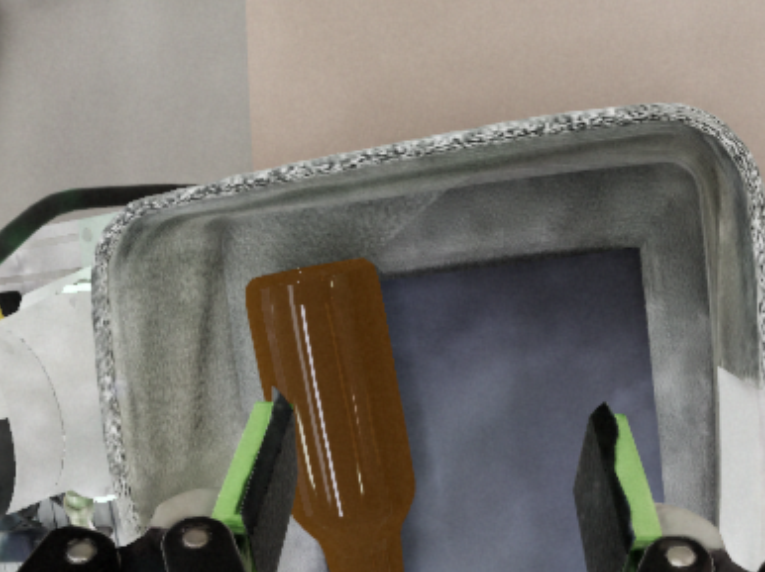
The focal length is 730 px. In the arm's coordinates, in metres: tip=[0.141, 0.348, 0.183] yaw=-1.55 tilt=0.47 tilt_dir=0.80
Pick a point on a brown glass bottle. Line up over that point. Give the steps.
Brown glass bottle: pixel (355, 489)
Going straight down, the gripper lands at: (556, 336)
Error right in the picture ≈ -0.062 m
Error up in the picture ≈ -0.058 m
Picture right, in the arm's axes = (cos(yaw), sin(yaw)) = (cos(-1.55), sin(-1.55)) = (0.021, -1.000)
Picture up, in the arm's axes = (-sin(yaw), cos(yaw)) = (1.000, 0.021)
Move = error right * picture right + error up * picture up = -0.062 * (0.021, -1.000) + (-0.058) * (1.000, 0.021) = (-0.059, 0.061) m
New position = tip + move = (0.141, 0.348) + (-0.059, 0.061) = (0.082, 0.409) m
Distance to move = sqrt((-0.059)^2 + 0.061^2) = 0.085 m
Already lined up (within 0.02 m)? 0.085 >= 0.02, so no
